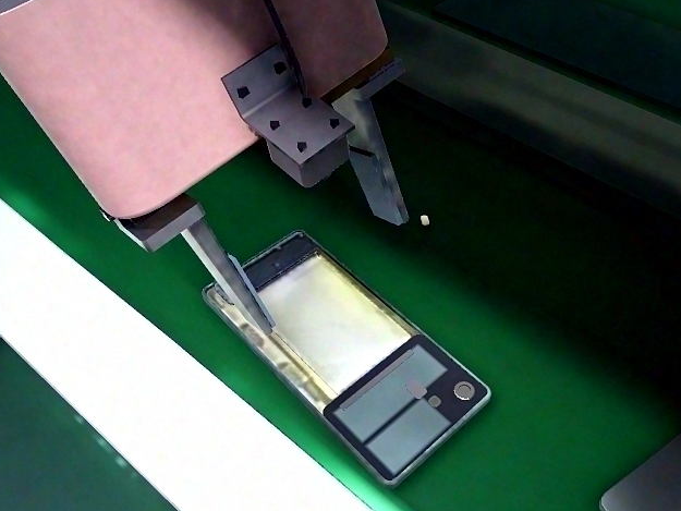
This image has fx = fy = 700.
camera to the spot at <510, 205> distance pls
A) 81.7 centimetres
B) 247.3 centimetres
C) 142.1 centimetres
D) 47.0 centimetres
D
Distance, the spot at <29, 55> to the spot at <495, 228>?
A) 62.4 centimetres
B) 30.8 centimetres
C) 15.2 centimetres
B
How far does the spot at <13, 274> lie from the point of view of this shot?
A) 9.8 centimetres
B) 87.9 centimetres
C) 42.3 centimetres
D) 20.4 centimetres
C
